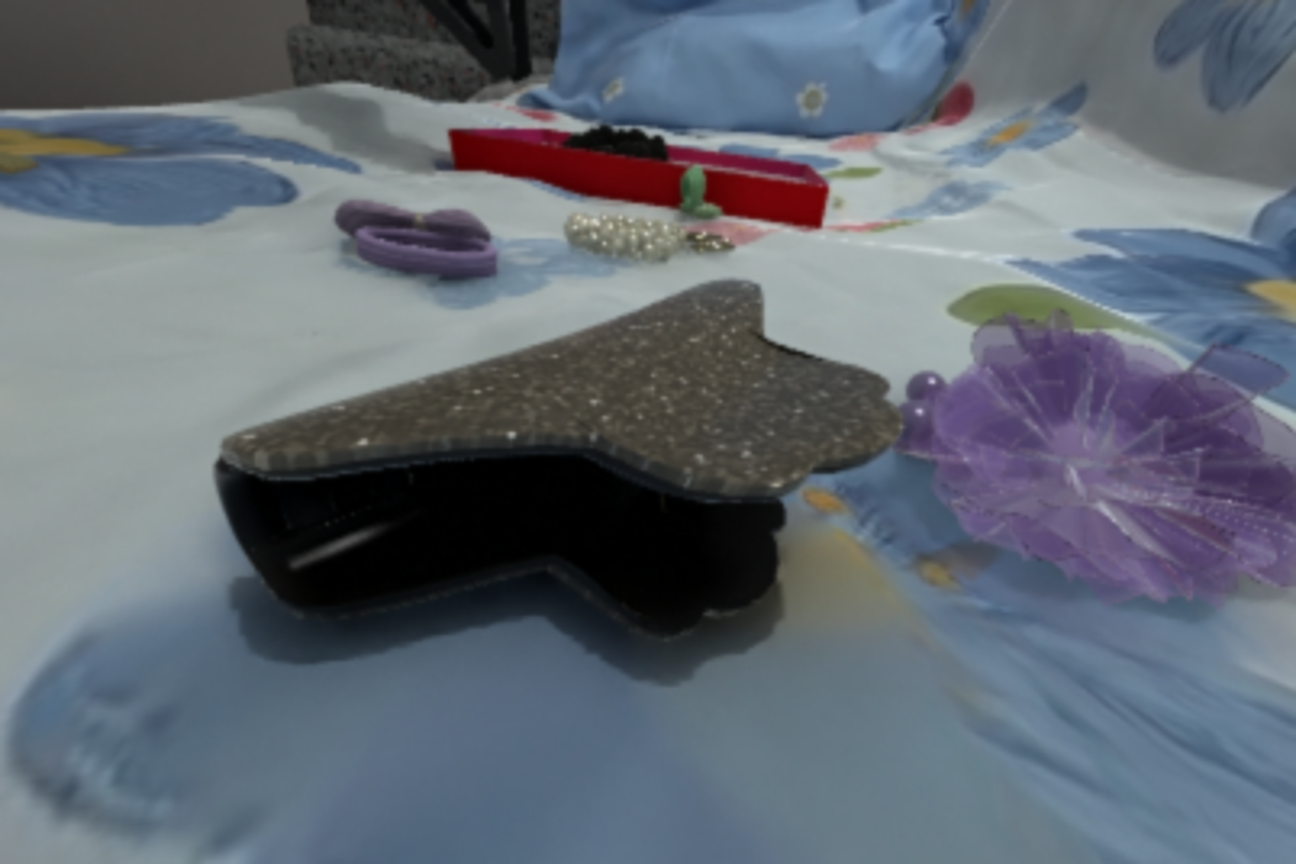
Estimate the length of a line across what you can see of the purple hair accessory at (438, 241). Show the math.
True size: about 5.7 cm
Edges: (341, 231), (492, 247)
Size in the image = sqrt((492 - 341)^2 + (247 - 231)^2) = 152 px
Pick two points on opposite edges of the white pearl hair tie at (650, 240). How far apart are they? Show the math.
True size: about 7.8 cm
Edges: (564, 228), (726, 251)
Size in the image = sqrt((726 - 564)^2 + (251 - 228)^2) = 164 px
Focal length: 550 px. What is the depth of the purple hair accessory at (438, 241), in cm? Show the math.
Depth = focal length * true size / size in the image = 550 * 5.7 / 152 = 20.6 cm
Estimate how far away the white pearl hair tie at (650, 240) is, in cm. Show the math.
Depth = focal length * true size / size in the image = 550 * 7.8 / 164 = 26.2 cm
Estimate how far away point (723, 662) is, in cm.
7.3
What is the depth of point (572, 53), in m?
1.042
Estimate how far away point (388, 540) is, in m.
0.076
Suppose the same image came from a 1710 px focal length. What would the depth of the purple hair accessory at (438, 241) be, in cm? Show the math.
Depth = focal length * true size / size in the image = 1710 * 5.7 / 152 = 64.1 cm
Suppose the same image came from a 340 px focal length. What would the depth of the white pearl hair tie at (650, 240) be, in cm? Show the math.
Depth = focal length * true size / size in the image = 340 * 7.8 / 164 = 16.2 cm
